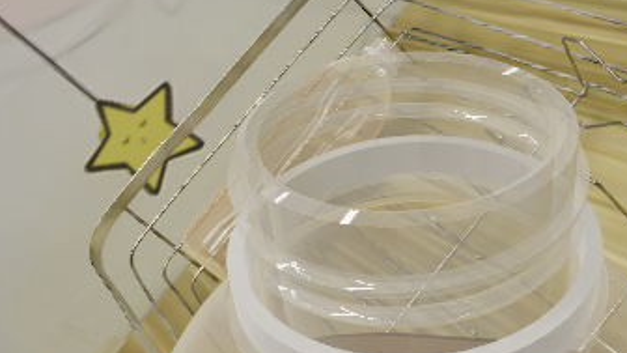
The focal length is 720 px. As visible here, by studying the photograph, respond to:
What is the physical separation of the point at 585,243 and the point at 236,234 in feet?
0.090

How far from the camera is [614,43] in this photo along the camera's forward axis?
493 mm

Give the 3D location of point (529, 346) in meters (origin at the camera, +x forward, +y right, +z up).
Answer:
(0.045, 0.014, -0.011)

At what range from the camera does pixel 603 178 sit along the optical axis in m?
0.430

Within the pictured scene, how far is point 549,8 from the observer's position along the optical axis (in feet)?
1.833

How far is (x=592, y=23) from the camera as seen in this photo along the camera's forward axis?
52.0cm

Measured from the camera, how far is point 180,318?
0.591m

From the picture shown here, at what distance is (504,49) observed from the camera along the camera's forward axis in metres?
0.560

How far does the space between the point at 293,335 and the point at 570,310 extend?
0.019 metres

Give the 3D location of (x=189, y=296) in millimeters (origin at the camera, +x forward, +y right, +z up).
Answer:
(602, -101, -98)

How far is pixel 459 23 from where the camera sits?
24.26 inches

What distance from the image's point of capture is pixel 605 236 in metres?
0.405

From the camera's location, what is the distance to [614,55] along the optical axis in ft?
1.598

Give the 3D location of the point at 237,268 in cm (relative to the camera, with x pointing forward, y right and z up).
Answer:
(5.5, -0.6, -0.7)
